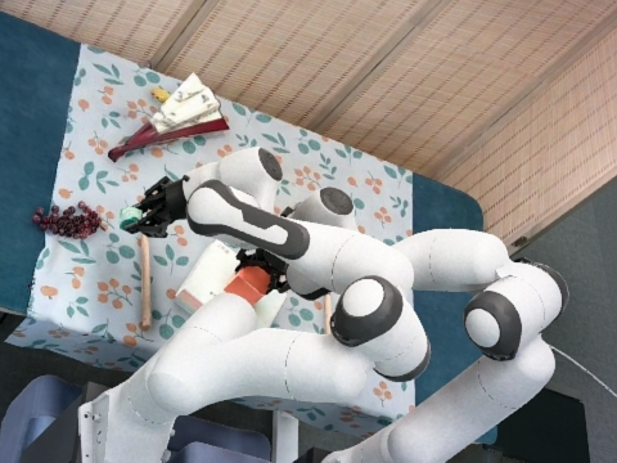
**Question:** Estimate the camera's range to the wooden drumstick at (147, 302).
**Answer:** About 2.43 meters.

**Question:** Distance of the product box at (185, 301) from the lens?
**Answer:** About 2.48 meters.

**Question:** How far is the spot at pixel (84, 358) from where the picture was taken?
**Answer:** About 2.45 meters.

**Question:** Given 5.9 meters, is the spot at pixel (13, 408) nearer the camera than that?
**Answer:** Yes.

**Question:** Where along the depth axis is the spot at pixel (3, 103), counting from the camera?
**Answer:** About 2.51 meters.

